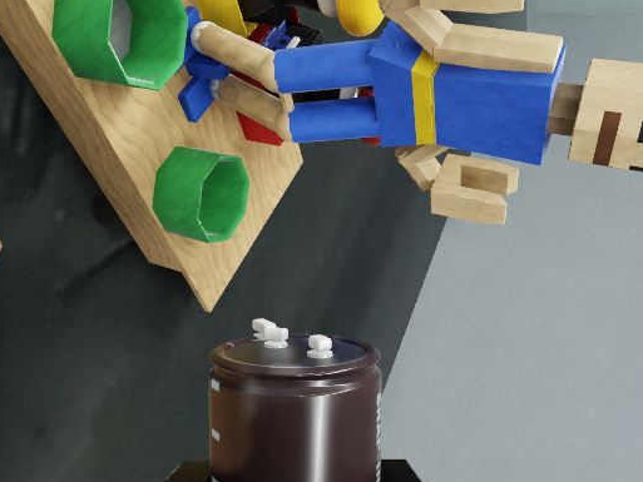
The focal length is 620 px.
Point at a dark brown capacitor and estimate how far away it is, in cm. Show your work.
Location: (286, 432)
Edges: (209, 433), (381, 433)
Apparent size = 381 − 209 = 172 px
Physical size ≈ 2.7 cm
Depth = focal length × physical size / apparent size = 620 × 2.7 / 172 = 9.7 cm
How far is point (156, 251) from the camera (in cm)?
27.3
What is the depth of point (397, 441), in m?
0.716
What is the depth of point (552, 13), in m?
0.998
